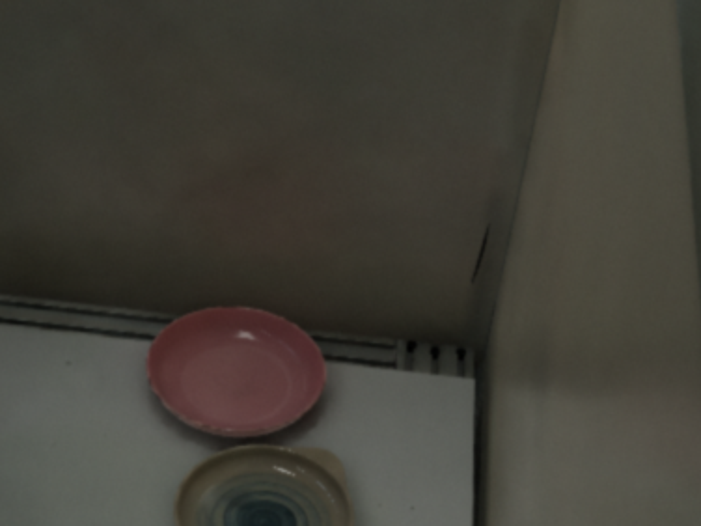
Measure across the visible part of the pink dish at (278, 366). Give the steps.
True size ~ 20.1 cm
Edge pixels: (145, 371), (326, 371)
Size in pixels = 326 - 145 = 181 px
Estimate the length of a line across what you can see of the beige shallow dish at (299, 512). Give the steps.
True size ~ 18.7 cm
Edge pixels: (173, 517), (353, 517)
Size in pixels = 353 - 173 = 180 px
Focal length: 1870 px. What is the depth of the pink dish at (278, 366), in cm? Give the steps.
Distance from the camera = focal length * true size / size in pixels = 1870 * 20.1 / 181 = 207.7 cm
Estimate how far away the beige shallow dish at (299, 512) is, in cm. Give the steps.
Distance from the camera = focal length * true size / size in pixels = 1870 * 18.7 / 180 = 194.3 cm
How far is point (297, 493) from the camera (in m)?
1.98
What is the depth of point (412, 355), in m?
2.18
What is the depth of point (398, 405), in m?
2.10
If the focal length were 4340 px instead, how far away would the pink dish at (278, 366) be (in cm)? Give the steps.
Distance from the camera = focal length * true size / size in pixels = 4340 * 20.1 / 181 = 482.0 cm
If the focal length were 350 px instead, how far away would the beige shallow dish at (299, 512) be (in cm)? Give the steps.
Distance from the camera = focal length * true size / size in pixels = 350 * 18.7 / 180 = 36.4 cm
